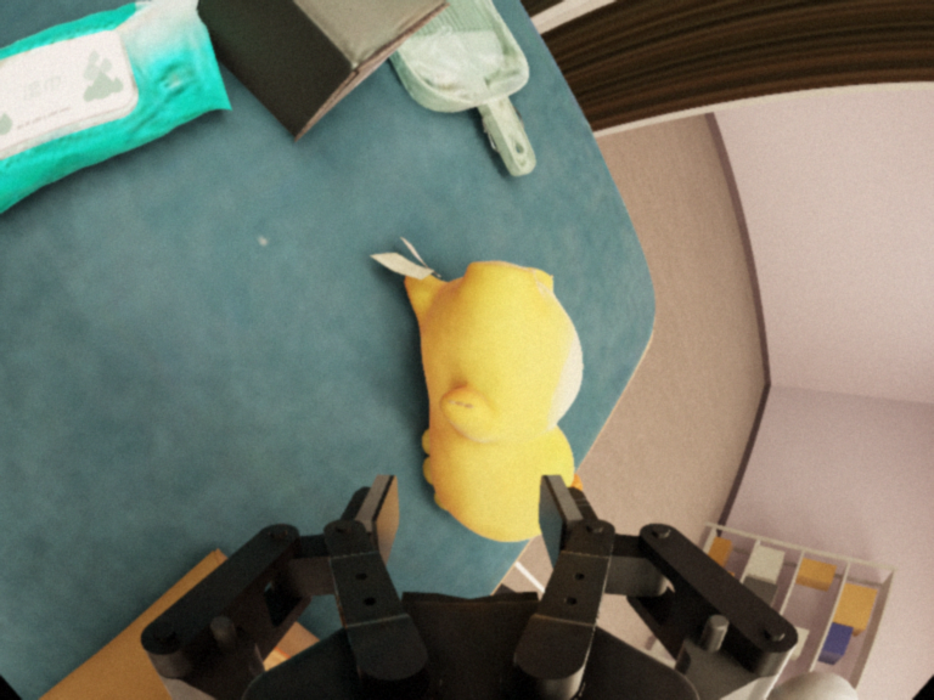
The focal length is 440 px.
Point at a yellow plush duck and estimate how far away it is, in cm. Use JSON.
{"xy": [483, 394], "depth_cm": 24.1}
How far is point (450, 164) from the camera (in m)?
0.329
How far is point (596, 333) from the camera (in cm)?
47.3
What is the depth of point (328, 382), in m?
0.280
